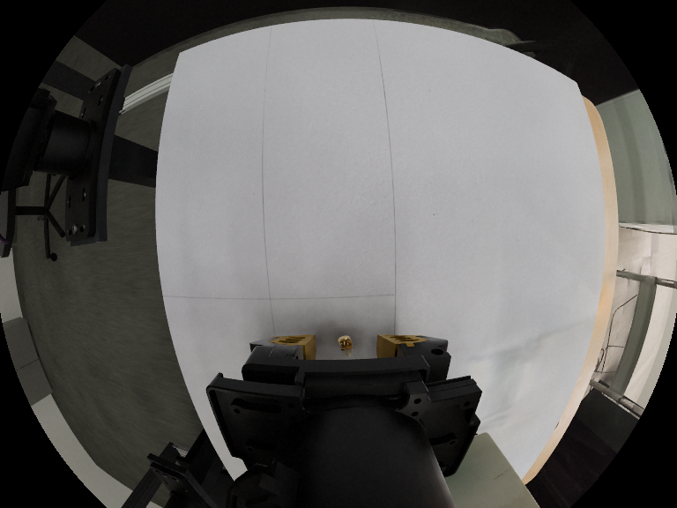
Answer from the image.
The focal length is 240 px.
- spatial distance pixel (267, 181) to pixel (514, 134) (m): 0.217
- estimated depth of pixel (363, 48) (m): 0.147
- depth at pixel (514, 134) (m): 0.153
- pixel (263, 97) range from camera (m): 0.152
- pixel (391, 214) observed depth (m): 0.161
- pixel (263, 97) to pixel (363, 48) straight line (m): 0.096
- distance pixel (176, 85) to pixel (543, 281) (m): 0.400
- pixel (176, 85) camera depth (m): 0.149
